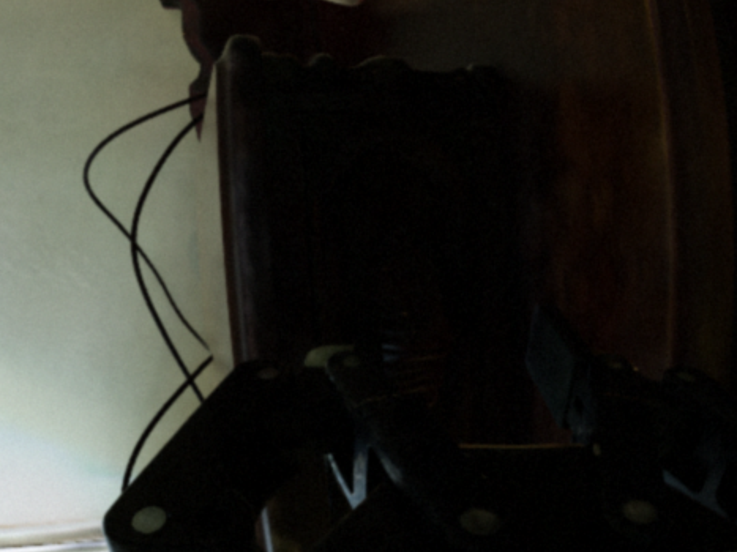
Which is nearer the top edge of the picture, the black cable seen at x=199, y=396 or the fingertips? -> The fingertips are closer to the top edge than the black cable seen at x=199, y=396.
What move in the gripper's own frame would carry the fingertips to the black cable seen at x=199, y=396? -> Using the gripper's own axes, the move from the fingertips to the black cable seen at x=199, y=396 is 147 millimetres to the left, 134 millimetres down and 172 millimetres forward.
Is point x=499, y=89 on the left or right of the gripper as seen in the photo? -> Point x=499, y=89? right.
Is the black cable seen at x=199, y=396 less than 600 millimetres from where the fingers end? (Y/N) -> Y
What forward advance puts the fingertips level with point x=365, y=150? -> 59 millimetres in the pointing direction.
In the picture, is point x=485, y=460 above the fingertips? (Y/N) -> N.
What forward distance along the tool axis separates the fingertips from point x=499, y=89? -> Around 89 millimetres to go.
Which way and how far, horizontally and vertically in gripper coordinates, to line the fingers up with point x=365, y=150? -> The in-plane displacement from the gripper axis to point x=365, y=150 amounts to 28 millimetres to the left and 48 millimetres up.
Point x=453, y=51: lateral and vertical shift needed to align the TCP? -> About 17 millimetres to the right and 92 millimetres up.
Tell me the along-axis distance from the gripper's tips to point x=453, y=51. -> Approx. 131 millimetres.
